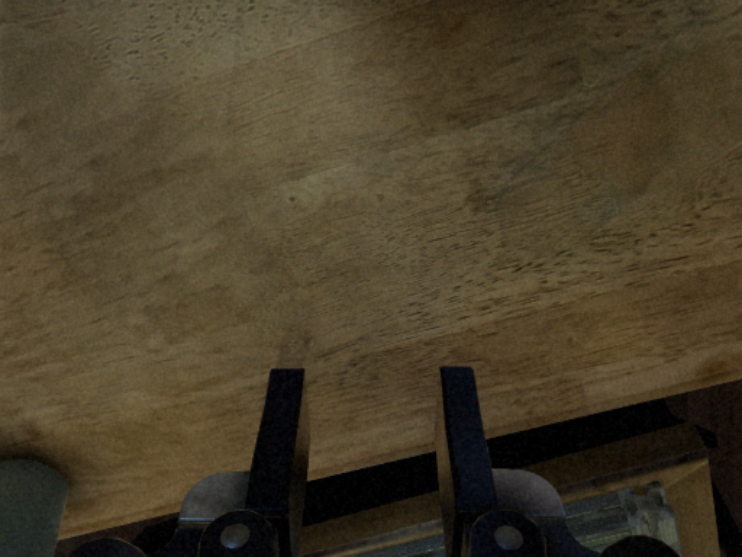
Are the gripper and the spot at x=448, y=282 aligned to within 2 in?
No
Which way should the end effector shift to line up with the spot at x=549, y=276, left or right? Answer in a sentence.
For the spot at x=549, y=276, it's right.
distance camera the spot at x=190, y=269
Give it in inches. Answer in a sentence.
The spot at x=190, y=269 sits about 15 in away.
Sideways adjustment for the spot at x=190, y=269 in inches? Tell me briefly.
Probably 4 in left.
